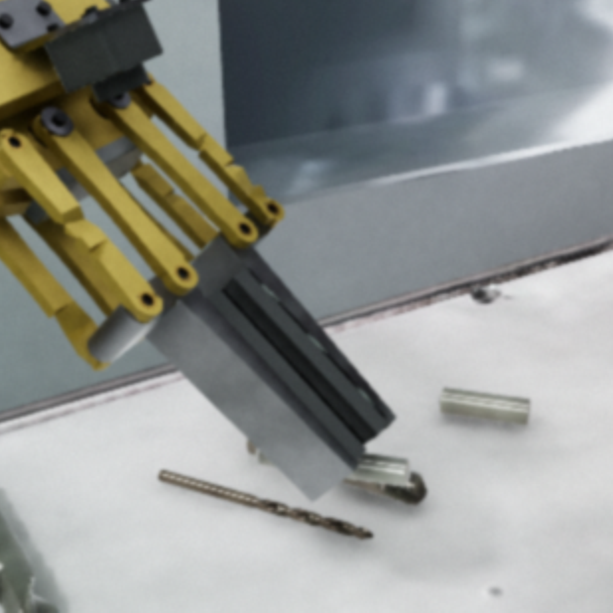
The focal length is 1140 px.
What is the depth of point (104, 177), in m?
0.337
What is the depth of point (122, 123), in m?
0.359
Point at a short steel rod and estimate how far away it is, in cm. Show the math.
Location: (487, 403)
Edge pixels: (438, 399), (529, 412)
Size in pixels = sqrt((529 - 438)^2 + (412 - 399)^2) = 92 px
Actual size: about 3.6 cm
Depth = focal length * actual size / size in pixels = 1140 * 3.6 / 92 = 44.6 cm
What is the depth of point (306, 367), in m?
0.357
